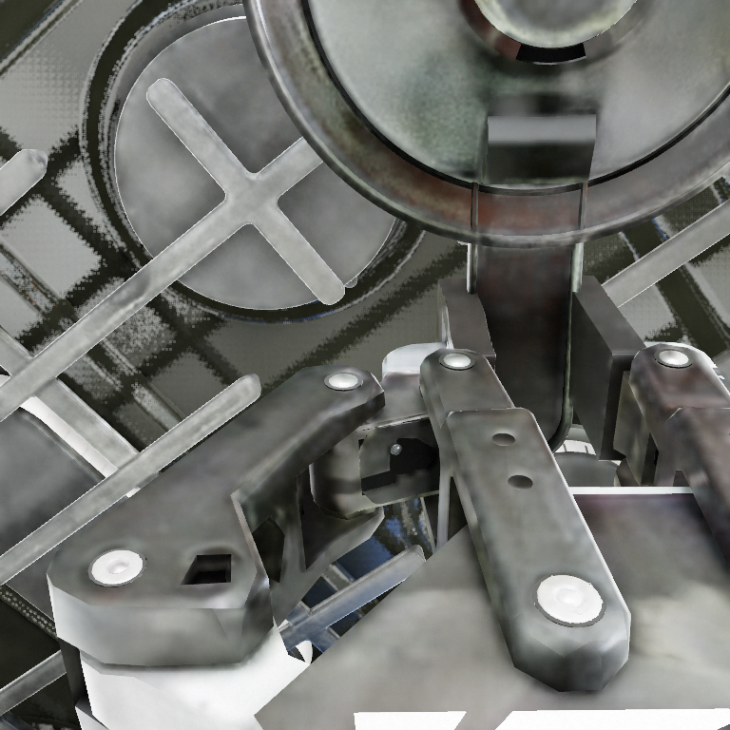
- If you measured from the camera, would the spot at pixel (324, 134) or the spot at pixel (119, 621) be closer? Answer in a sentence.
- Depth-wise, of the spot at pixel (324, 134) and the spot at pixel (119, 621), the nearer is the spot at pixel (119, 621).
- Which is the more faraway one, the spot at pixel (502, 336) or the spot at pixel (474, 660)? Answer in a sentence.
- Depth comparison of the spot at pixel (502, 336) and the spot at pixel (474, 660): the farther is the spot at pixel (502, 336).
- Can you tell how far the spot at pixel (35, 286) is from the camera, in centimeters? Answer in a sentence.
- The distance from the camera to the spot at pixel (35, 286) is 32.8cm.
